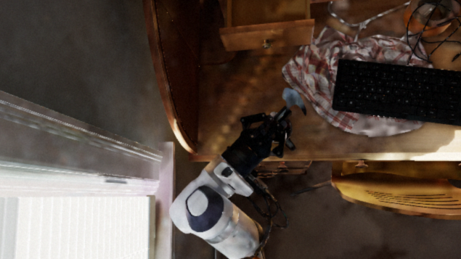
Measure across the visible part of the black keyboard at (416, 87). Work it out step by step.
Actual size ~ 13.4 cm
Edge pixels: (413, 120), (419, 66)
Size in the image = sqrt((419 - 413)**2 + (120 - 66)**2) = 54 px
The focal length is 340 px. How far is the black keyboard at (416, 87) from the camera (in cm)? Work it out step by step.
Depth = focal length * actual size / size in the image = 340 * 13.4 / 54 = 84.4 cm
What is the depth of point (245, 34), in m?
0.74
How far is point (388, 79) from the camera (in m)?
0.85
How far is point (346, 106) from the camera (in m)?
0.86
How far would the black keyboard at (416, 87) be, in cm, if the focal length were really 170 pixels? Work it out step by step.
Depth = focal length * actual size / size in the image = 170 * 13.4 / 54 = 42.2 cm
